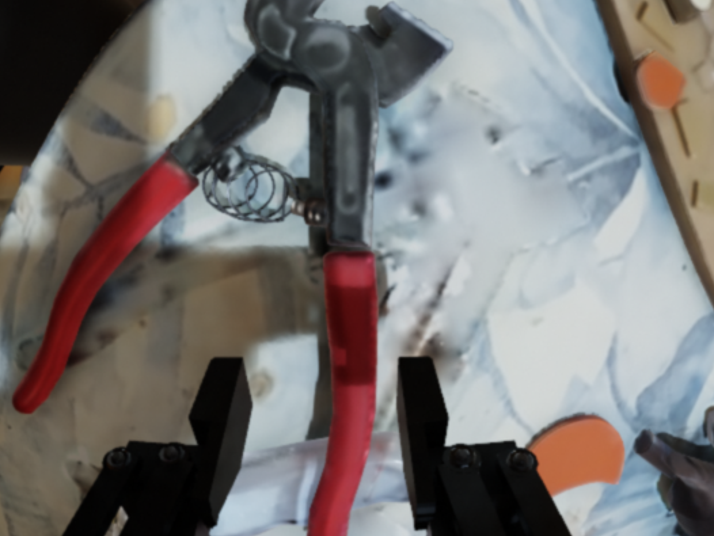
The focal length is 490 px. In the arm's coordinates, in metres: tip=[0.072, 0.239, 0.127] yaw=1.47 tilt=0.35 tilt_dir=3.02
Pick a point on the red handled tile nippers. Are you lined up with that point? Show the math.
Red handled tile nippers: at (285, 8)
Where the gripper would land: (328, 323)
Gap right in the image ≈ -0.011 m
Gap up in the image ≈ 0.096 m
Image right, in the arm's axes = (cos(yaw), sin(yaw)) = (cos(1.47), sin(1.47)) = (0.101, 0.995)
Image up, in the arm's axes = (-sin(yaw), cos(yaw)) = (-0.995, 0.101)
Move = gap right × image right + gap up × image up = -0.011 × (0.101, 0.995) + 0.096 × (-0.995, 0.101) = (-0.097, -0.001) m
Target = tip + move = (0.072, 0.239) + (-0.097, -0.001) = (-0.025, 0.238) m
Distance to move = √((-0.097)² + (-0.001)²) = 0.097 m
Lined up (within 0.02 m)? 0.097 ≥ 0.02, so no
